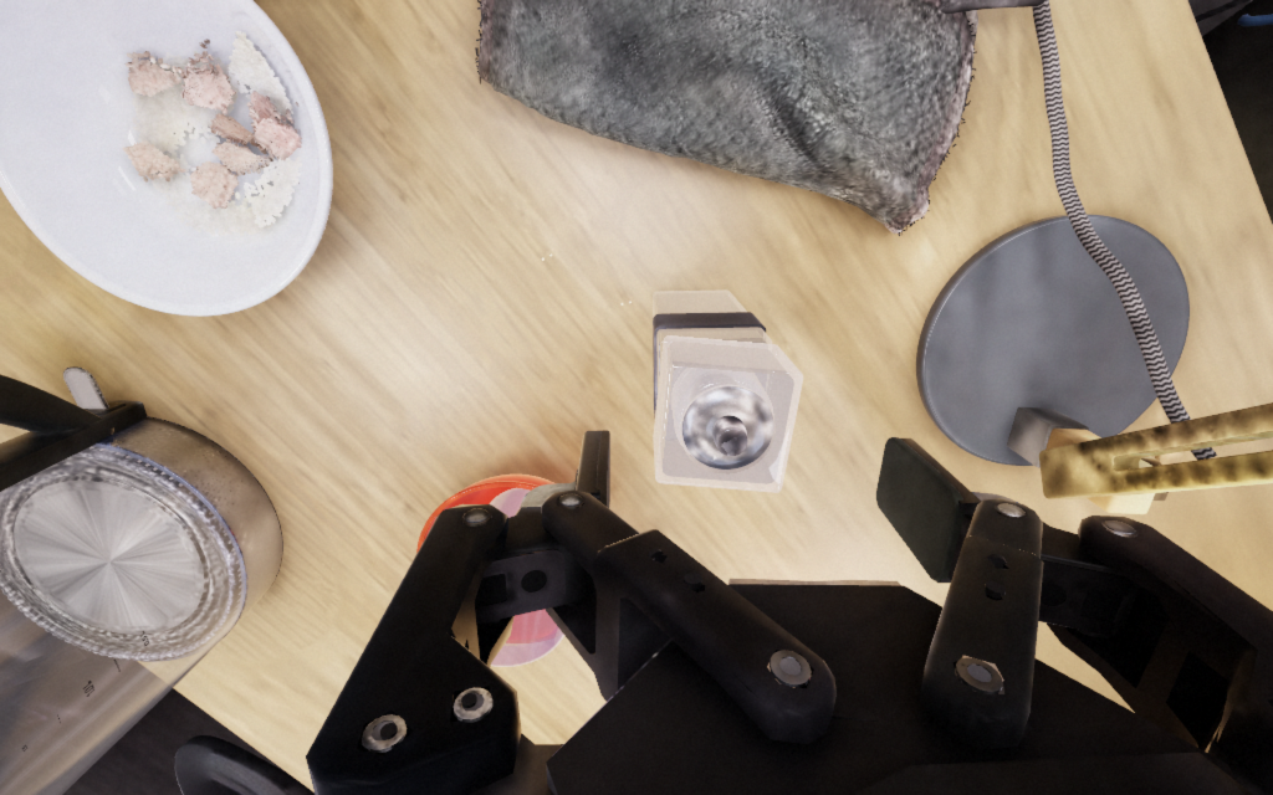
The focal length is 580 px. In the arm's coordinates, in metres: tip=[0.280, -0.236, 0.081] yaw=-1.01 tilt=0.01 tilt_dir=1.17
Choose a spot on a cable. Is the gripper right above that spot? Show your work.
Cable: pixel (1124, 285)
Spot straight below the gripper: (734, 436)
Gap right in the picture ≈ 0.180 m
Gap up in the picture ≈ 0.038 m
Picture right, in the arm's axes = (cos(yaw), sin(yaw)) = (cos(-1.01), sin(-1.01)) = (0.532, -0.847)
Picture up, in the arm's axes = (-sin(yaw), cos(yaw)) = (0.847, 0.532)
Move = gap right × picture right + gap up × picture up = 0.180 × (0.532, -0.847) + 0.038 × (0.847, 0.532) = (0.128, -0.132) m
New position = tip + move = (0.280, -0.236) + (0.128, -0.132) = (0.408, -0.368) m
Length of the move = √(0.128² + (-0.132)²) = 0.184 m
Lined up (within 0.02 m)? 0.184 ≥ 0.02, so no
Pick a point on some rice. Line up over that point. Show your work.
Rice: pixel (257, 81)
Spot straight below the gripper: (734, 436)
Gap right in the picture ≈ -0.220 m
Gap up in the picture ≈ 0.120 m
Picture right, in the arm's axes = (cos(yaw), sin(yaw)) = (cos(-1.01), sin(-1.01)) = (0.532, -0.847)
Picture up, in the arm's axes = (-sin(yaw), cos(yaw)) = (0.847, 0.532)
Move = gap right × picture right + gap up × picture up = -0.220 × (0.532, -0.847) + 0.120 × (0.847, 0.532) = (-0.015, 0.250) m
New position = tip + move = (0.280, -0.236) + (-0.015, 0.250) = (0.265, 0.014) m
Length of the move = √((-0.015)² + 0.250²) = 0.250 m
Lined up before moving (within 0.02 m)? 0.250 ≥ 0.02, so no
